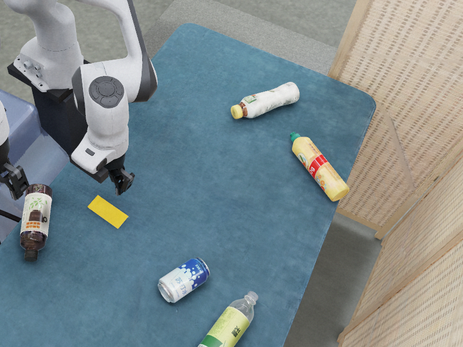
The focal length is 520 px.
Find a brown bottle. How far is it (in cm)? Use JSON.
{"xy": [42, 196], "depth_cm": 130.1}
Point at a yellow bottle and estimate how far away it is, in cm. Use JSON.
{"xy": [331, 183], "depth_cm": 141.5}
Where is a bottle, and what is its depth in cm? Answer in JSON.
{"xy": [227, 326], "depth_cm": 115.5}
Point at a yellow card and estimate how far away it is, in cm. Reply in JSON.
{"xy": [107, 211], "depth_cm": 136.1}
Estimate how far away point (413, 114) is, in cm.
171.8
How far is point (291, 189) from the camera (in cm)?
145.5
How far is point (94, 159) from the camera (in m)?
1.10
